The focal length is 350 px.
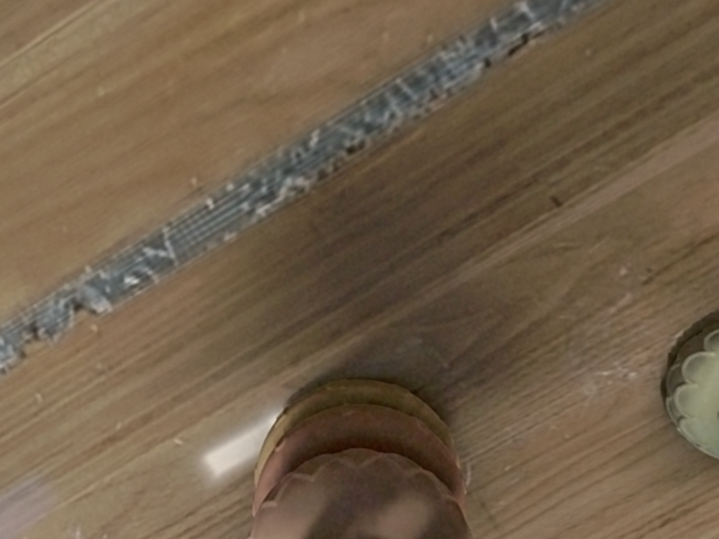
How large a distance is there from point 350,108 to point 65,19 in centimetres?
12.3

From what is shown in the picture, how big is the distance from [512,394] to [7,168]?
0.247m

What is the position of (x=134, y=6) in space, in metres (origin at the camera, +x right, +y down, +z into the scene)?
(-0.092, -0.106, 0.161)

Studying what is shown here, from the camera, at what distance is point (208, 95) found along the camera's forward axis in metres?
0.160

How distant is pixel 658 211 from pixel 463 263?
8.9 cm

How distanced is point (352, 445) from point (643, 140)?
178mm

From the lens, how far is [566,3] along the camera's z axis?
0.522 feet

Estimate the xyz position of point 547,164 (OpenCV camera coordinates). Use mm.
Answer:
(83, -44, 159)

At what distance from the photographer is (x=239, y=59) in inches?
6.30

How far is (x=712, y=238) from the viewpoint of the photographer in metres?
0.158

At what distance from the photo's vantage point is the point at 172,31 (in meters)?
0.160

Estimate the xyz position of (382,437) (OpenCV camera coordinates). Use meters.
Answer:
(0.009, 0.064, 0.123)

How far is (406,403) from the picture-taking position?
0.143 metres

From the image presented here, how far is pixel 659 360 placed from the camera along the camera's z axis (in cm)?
15.8

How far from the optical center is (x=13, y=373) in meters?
0.160

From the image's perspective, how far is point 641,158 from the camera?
15.8cm

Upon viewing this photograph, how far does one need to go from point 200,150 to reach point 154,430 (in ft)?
0.429
